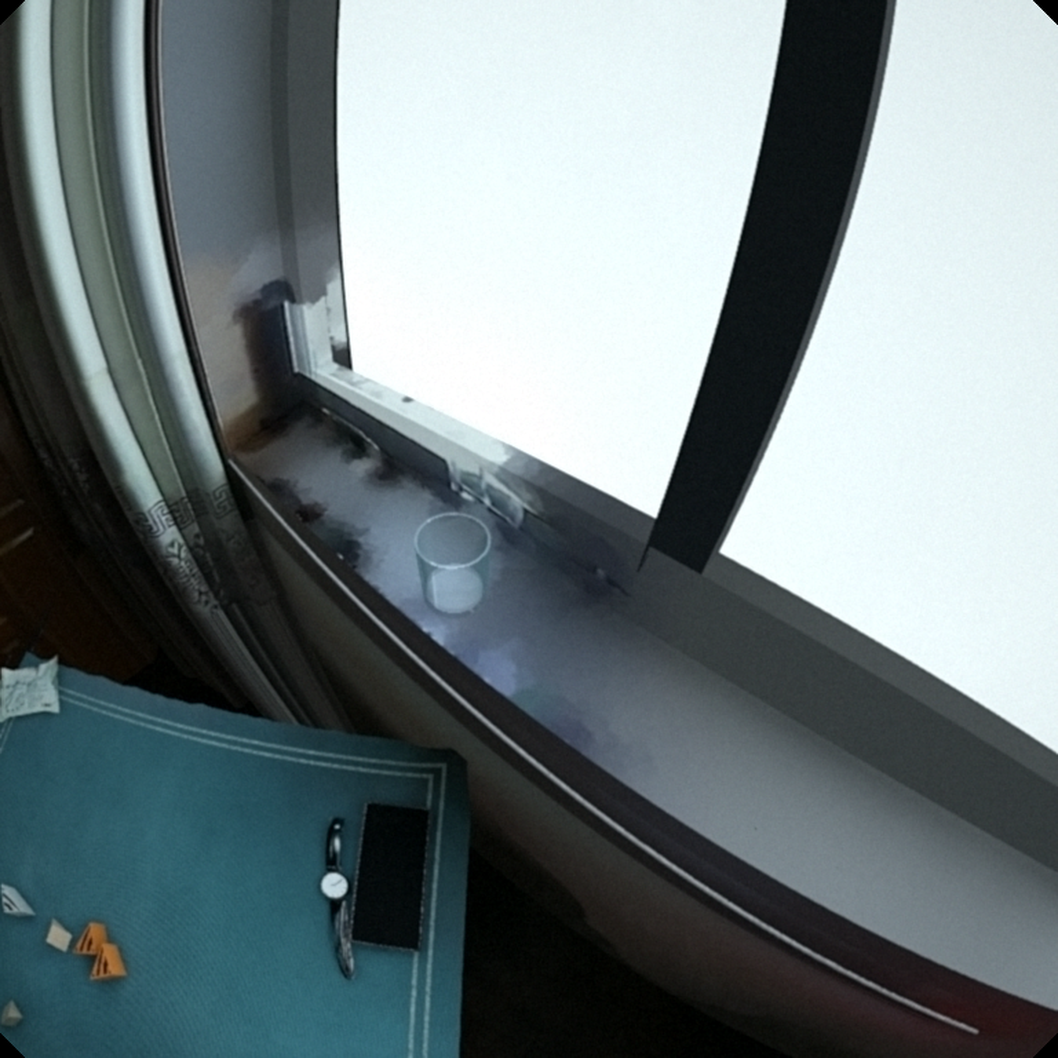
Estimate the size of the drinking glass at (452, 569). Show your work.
True size ≈ 8.6 cm
Endpoints: (452, 512), (452, 618)
Size in the image = 618 − 512 = 106 px
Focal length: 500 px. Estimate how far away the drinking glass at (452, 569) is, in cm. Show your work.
Distance from the camera = focal length × true size / size in the image = 500 × 8.6 / 106 = 40.6 cm
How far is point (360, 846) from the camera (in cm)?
46.1
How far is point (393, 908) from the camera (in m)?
0.416
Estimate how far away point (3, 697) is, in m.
0.462
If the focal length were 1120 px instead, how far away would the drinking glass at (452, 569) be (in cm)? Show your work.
Distance from the camera = focal length × true size / size in the image = 1120 × 8.6 / 106 = 90.9 cm
